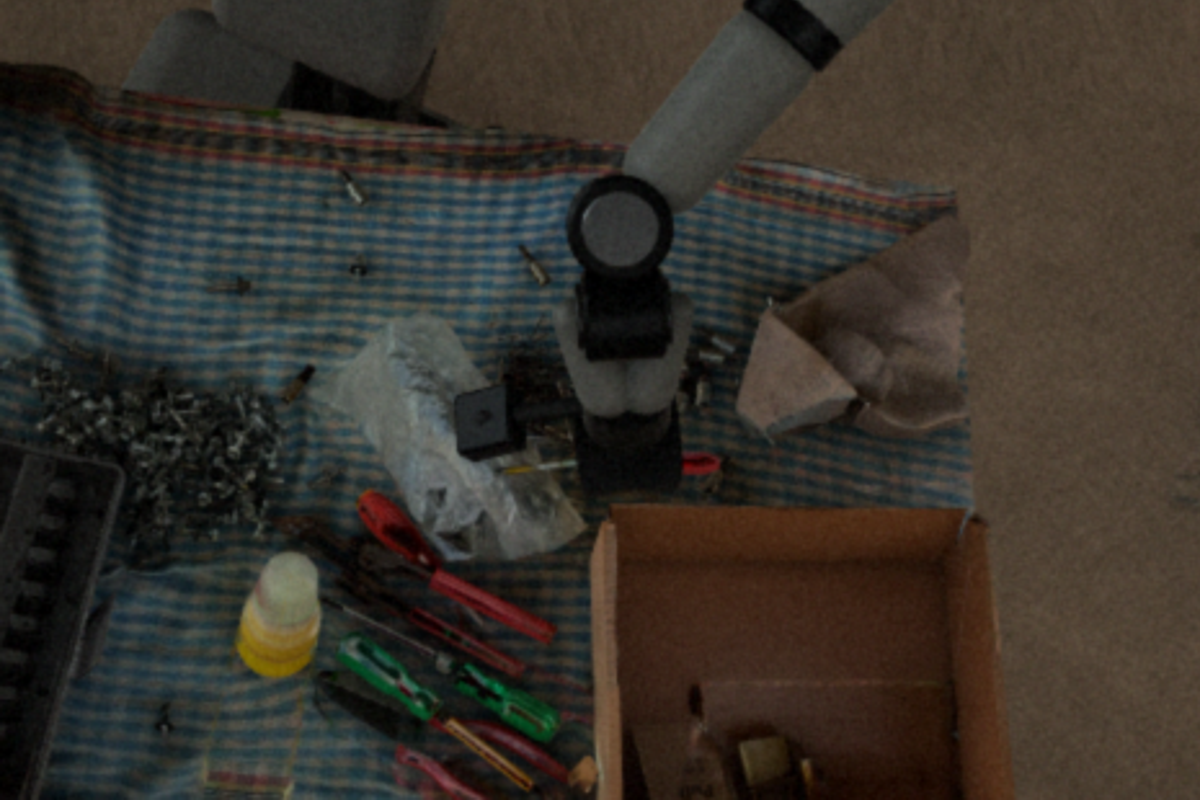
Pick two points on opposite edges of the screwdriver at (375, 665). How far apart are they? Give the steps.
True size ~ 8.0 cm
Edges: (340, 640), (438, 709)
Size in pixels = sqrt((438 - 340)**2 + (709 - 640)**2) = 120 px
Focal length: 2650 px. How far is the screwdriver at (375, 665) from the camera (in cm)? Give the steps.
Distance from the camera = focal length * true size / size in pixels = 2650 * 8.0 / 120 = 176.7 cm
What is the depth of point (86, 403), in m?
1.815
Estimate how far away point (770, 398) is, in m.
1.935
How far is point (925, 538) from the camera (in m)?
1.909
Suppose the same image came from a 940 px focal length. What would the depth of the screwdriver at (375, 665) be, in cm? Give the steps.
Distance from the camera = focal length * true size / size in pixels = 940 * 8.0 / 120 = 62.7 cm
